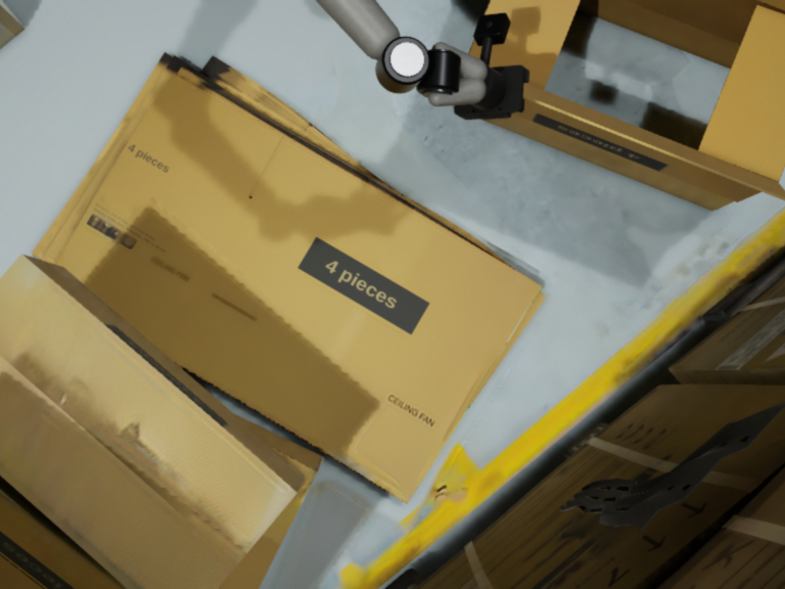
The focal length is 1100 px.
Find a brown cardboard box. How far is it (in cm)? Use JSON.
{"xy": [136, 441], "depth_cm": 162.6}
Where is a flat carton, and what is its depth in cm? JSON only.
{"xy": [210, 90], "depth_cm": 210.3}
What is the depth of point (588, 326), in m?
2.071
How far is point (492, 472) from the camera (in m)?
2.065
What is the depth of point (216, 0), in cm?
214.7
